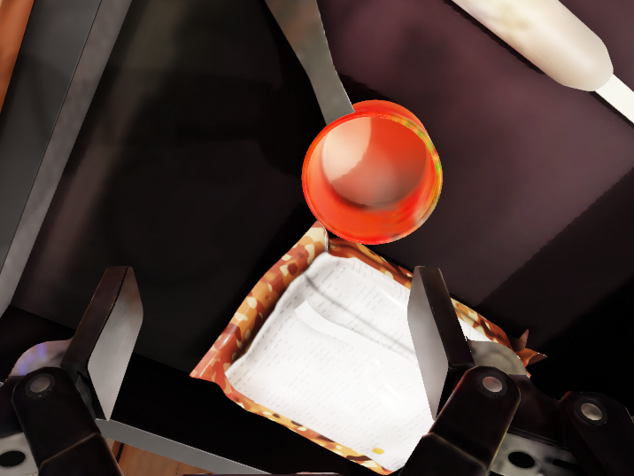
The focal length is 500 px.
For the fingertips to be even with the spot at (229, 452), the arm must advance 0.06m.
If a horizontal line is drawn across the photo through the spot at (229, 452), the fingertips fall above it.
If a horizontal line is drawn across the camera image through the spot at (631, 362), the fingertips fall above it.
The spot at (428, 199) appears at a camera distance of 0.21m.
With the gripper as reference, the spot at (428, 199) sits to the right.
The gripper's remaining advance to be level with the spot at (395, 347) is 0.06m.
